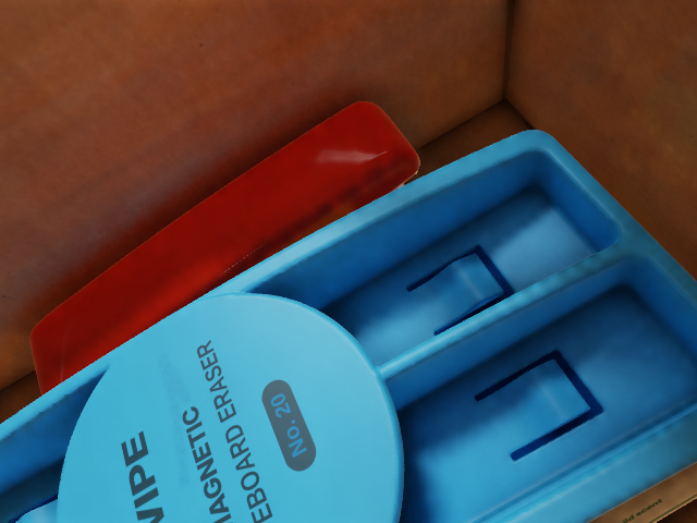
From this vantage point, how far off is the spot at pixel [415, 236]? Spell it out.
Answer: nine centimetres
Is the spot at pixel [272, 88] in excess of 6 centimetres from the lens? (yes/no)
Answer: yes
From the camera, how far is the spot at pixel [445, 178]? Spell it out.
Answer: eight centimetres
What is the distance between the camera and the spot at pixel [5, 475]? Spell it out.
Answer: nine centimetres
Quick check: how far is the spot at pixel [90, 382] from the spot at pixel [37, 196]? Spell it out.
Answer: four centimetres
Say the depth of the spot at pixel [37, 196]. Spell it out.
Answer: ten centimetres
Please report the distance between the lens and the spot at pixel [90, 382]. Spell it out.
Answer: eight centimetres
